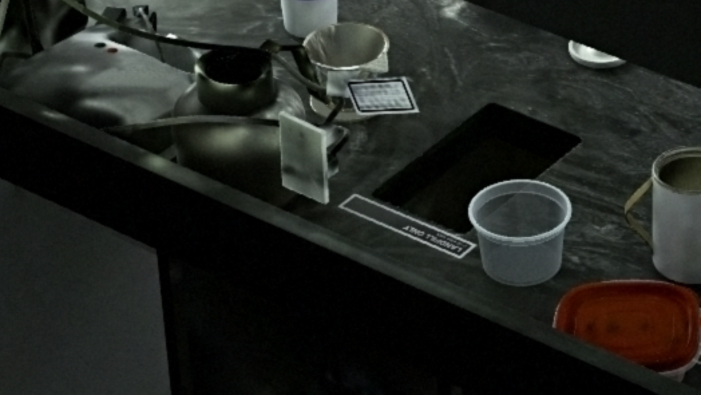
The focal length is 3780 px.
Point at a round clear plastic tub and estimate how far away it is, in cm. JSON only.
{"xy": [526, 210], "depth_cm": 438.5}
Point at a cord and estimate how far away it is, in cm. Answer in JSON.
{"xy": [234, 118], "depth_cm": 440.0}
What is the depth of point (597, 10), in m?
3.783
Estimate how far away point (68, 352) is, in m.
5.106
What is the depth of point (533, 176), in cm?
484.3
